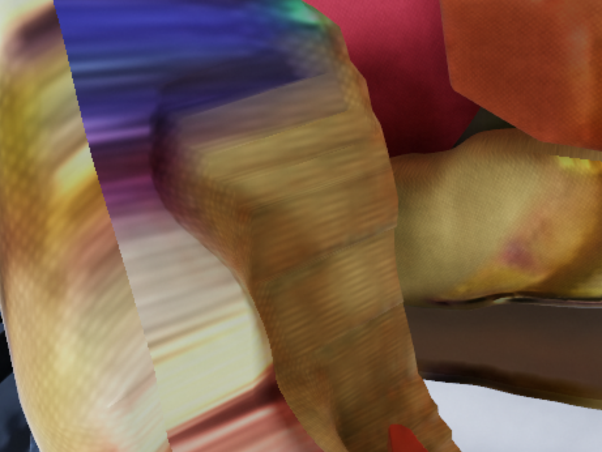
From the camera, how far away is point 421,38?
13.4 centimetres

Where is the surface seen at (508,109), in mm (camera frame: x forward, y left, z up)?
(111, -48, 27)

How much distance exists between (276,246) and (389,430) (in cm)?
3.9

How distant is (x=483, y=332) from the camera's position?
156 mm

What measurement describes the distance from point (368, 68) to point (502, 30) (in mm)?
44

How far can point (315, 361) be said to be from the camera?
0.252ft

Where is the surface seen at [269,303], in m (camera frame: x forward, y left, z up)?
(0.067, 0.004, -0.011)

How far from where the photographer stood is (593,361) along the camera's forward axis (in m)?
0.137

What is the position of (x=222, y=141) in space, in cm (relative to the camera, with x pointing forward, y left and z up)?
(5.2, 0.8, 0.9)

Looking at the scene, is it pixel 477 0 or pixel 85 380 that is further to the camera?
pixel 477 0

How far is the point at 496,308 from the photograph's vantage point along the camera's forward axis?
0.165 meters

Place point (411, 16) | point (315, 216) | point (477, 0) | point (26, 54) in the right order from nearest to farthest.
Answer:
1. point (26, 54)
2. point (315, 216)
3. point (477, 0)
4. point (411, 16)

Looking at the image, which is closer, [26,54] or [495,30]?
[26,54]

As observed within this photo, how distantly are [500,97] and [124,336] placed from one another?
100 millimetres

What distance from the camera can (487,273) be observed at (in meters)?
0.144

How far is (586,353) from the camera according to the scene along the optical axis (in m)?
0.140

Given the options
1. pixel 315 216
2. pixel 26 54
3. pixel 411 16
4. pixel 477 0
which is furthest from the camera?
pixel 411 16

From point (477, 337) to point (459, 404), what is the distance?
109mm

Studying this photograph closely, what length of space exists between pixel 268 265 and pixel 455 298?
0.107 m

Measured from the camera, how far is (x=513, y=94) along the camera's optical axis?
0.354 feet

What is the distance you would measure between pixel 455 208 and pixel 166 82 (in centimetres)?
10.4

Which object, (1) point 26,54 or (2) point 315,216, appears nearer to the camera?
(1) point 26,54

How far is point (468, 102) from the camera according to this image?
144 millimetres
